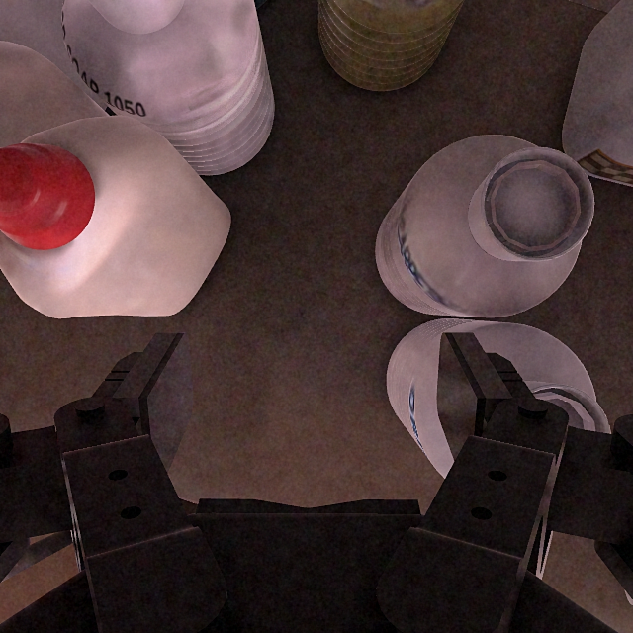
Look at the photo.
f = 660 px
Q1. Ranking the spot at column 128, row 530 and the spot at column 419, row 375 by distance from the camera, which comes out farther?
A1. spot at column 419, row 375

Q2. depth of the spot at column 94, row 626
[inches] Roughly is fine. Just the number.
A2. 3

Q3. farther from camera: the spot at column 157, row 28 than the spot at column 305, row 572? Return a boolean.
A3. true

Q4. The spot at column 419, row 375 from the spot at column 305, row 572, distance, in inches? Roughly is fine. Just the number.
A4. 10

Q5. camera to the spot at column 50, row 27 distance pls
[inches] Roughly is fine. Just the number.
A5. 14

